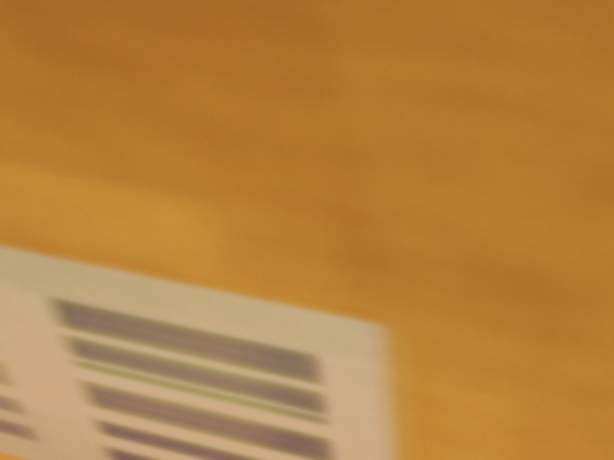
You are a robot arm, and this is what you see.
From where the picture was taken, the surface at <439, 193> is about 112 mm away.
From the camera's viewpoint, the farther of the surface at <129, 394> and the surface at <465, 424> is the surface at <129, 394>.
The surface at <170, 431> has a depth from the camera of 165 mm.
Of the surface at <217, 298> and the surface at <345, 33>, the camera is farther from the surface at <217, 298>.
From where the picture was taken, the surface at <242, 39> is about 111 mm away.
